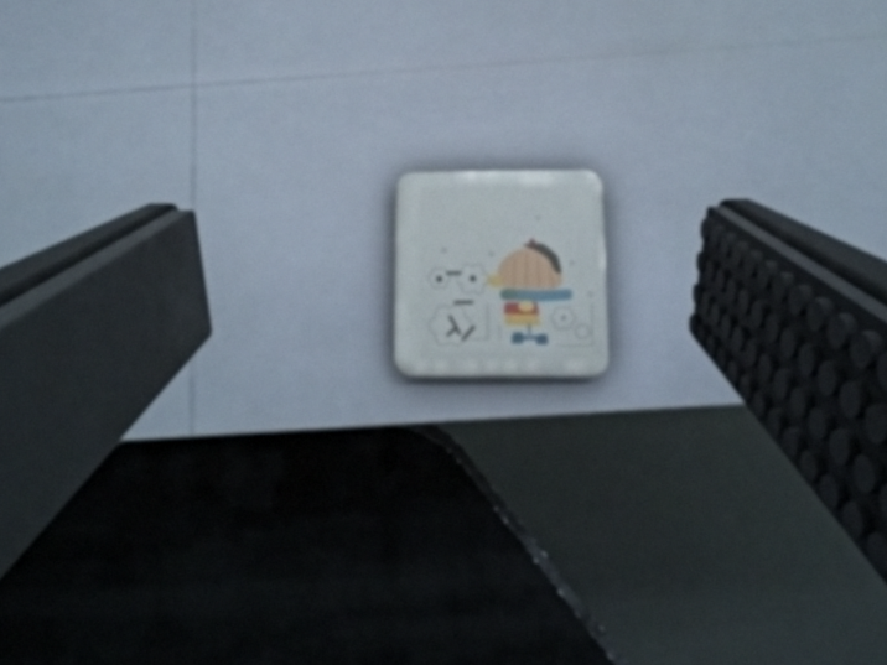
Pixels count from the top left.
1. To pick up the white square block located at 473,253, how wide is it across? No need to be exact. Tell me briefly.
Looks like 6 centimeters.
